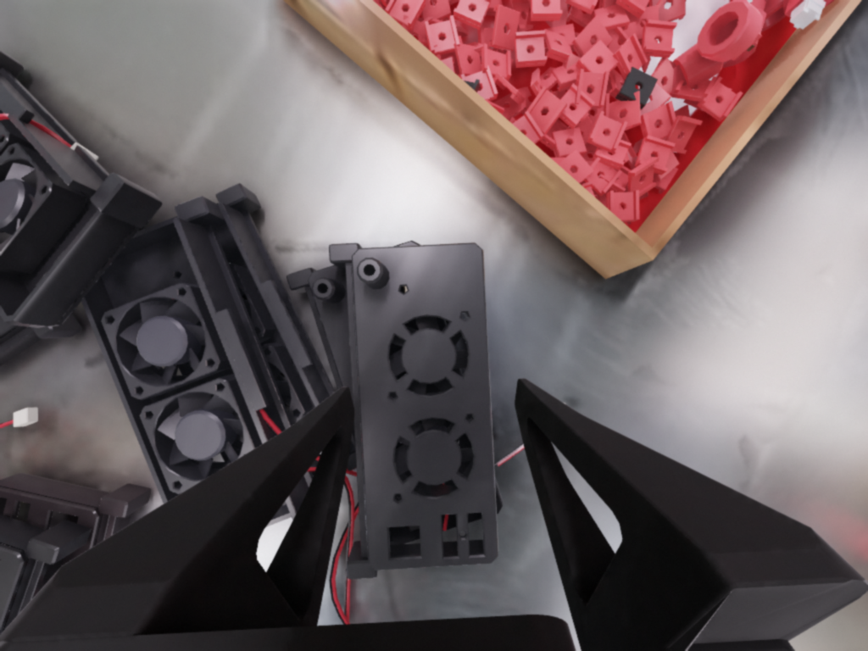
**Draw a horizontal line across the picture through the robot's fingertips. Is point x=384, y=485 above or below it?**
below

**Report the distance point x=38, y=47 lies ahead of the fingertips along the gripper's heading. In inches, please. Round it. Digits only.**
5

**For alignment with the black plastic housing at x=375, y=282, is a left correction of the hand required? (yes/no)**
yes

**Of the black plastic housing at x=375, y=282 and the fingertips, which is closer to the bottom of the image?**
the fingertips

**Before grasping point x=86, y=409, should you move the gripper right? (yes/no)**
no

